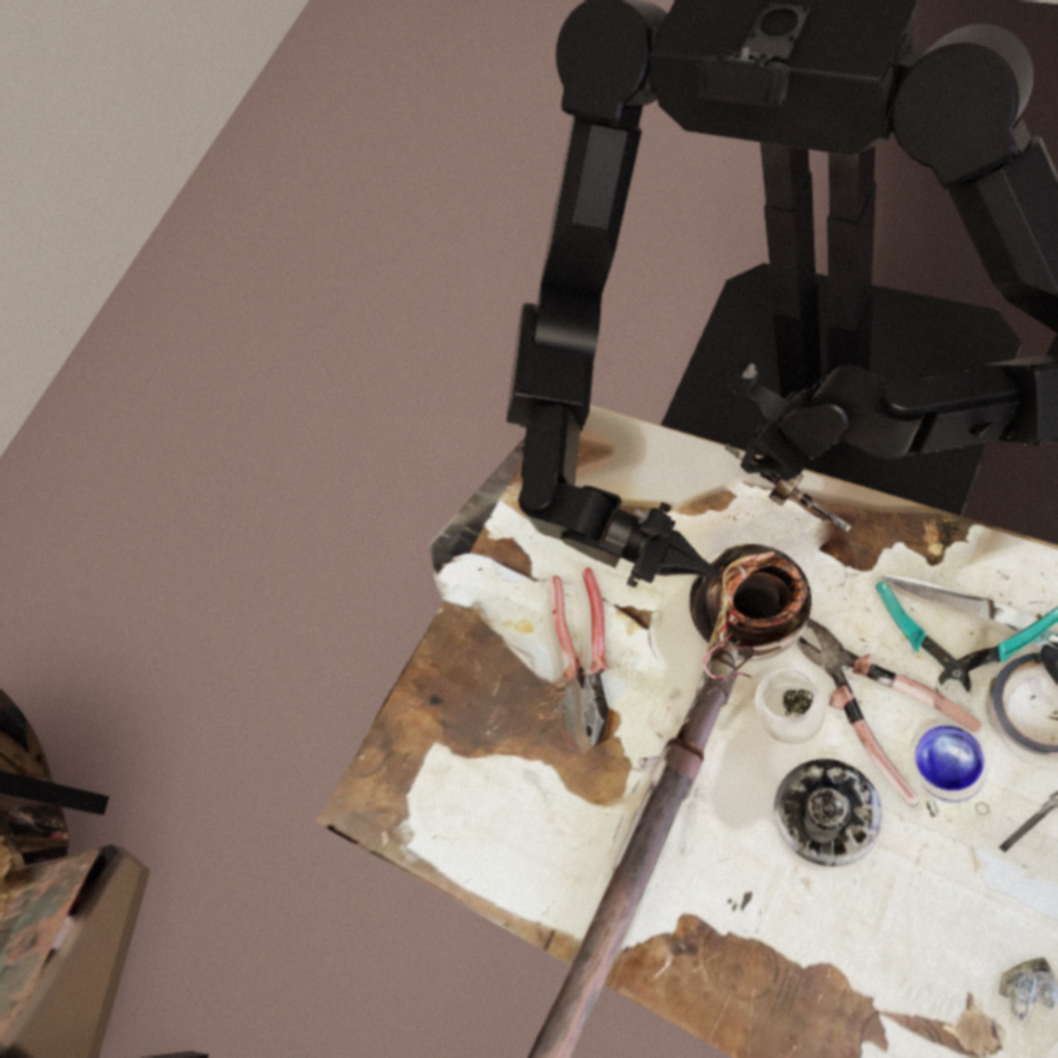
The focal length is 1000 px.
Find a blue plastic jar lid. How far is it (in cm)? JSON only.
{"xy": [953, 758], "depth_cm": 117.2}
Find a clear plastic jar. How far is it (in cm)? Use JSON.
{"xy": [779, 719], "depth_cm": 115.2}
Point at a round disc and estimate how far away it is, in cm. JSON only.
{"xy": [813, 813], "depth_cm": 116.4}
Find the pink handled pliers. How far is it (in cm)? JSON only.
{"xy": [832, 663], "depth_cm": 124.5}
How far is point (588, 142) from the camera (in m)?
1.218
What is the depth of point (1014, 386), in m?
1.079
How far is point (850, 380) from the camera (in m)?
1.093
